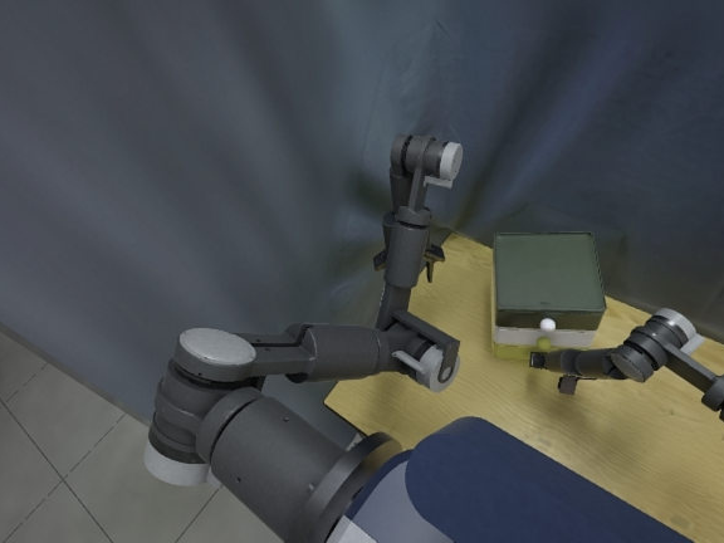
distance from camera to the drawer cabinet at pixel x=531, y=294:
97 centimeters
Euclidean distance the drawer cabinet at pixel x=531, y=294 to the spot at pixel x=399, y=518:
70 centimeters
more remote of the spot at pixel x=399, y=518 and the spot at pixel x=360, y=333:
the spot at pixel x=360, y=333
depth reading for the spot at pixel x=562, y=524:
19 centimeters
